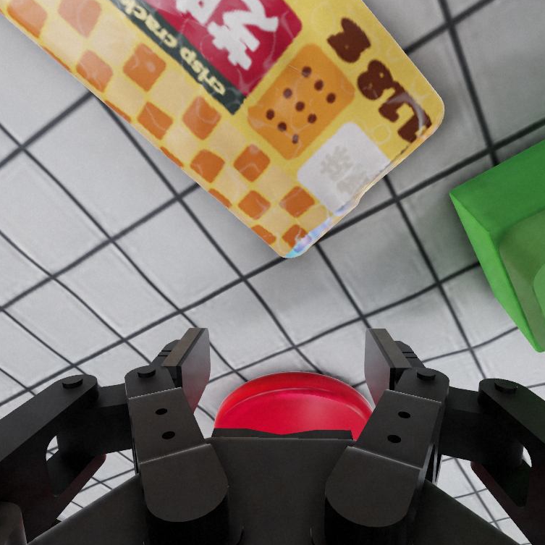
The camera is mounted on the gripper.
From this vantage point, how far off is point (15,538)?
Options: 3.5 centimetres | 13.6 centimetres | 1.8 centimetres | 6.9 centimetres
6.9 centimetres
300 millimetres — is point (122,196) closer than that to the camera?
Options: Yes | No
Yes
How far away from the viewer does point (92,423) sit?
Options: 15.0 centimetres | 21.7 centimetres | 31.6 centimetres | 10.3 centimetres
10.3 centimetres
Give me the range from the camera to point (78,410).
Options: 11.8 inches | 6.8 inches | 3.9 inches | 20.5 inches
3.9 inches
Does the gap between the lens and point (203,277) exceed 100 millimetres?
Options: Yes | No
Yes
